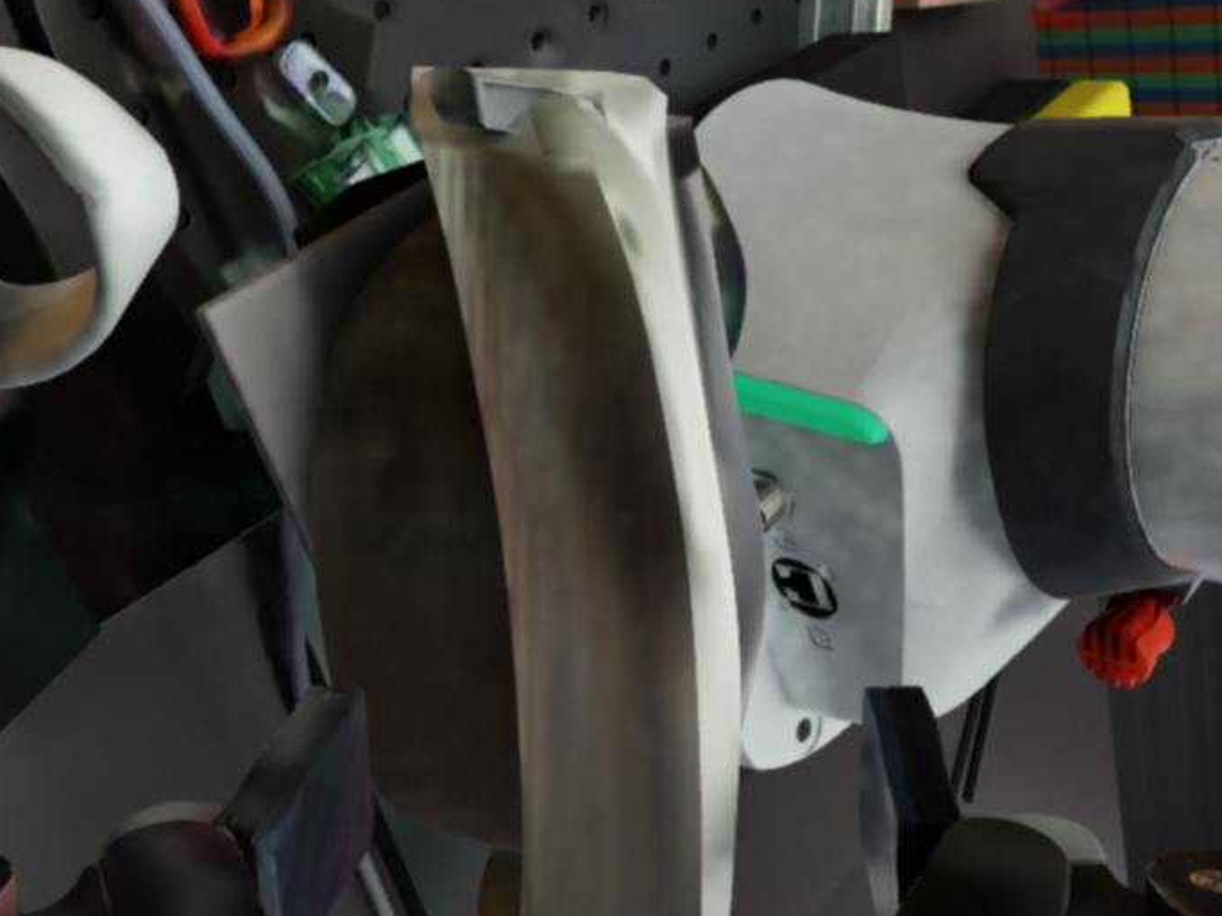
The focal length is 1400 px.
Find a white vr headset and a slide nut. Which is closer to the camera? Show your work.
White vr headset: at (569, 369), depth ≈ 15.6 cm
Slide nut: at (292, 59), depth ≈ 35.0 cm
Depths: 15.6 < 35.0
Answer: white vr headset
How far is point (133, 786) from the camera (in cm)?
37.1
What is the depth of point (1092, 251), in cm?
32.0
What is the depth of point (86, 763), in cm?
35.9
